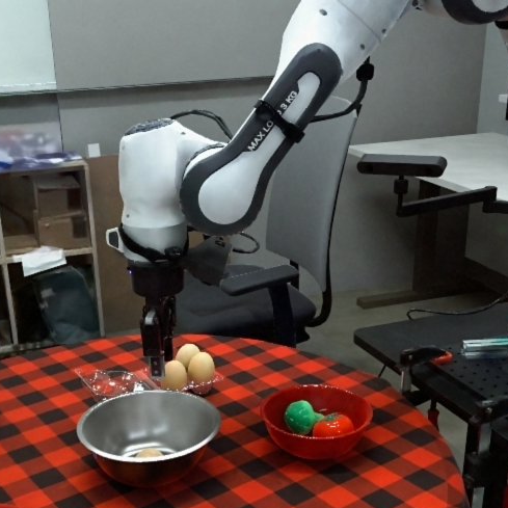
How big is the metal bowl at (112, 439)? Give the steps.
Physical span ≈ 17.8 cm
Opposite edges: (79, 438), (212, 438)
Span in pixels = 212 − 79 = 133 px
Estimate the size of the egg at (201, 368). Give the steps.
Physical span ≈ 5.1 cm
Opposite edges: (201, 352), (201, 383)
Span in pixels = 383 − 352 = 31 px
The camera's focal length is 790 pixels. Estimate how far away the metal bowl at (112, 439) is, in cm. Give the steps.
Distance = focal length × physical span / span in pixels = 790 × 17.8 / 133 = 105.7 cm
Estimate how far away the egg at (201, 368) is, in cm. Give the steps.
Distance = focal length × physical span / span in pixels = 790 × 5.1 / 31 = 130.0 cm
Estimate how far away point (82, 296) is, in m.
3.076
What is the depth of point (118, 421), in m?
1.168
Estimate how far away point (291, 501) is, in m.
1.039
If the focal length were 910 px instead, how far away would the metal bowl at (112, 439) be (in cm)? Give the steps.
Distance = focal length × physical span / span in pixels = 910 × 17.8 / 133 = 121.8 cm
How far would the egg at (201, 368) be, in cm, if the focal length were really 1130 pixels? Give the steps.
Distance = focal length × physical span / span in pixels = 1130 × 5.1 / 31 = 185.9 cm
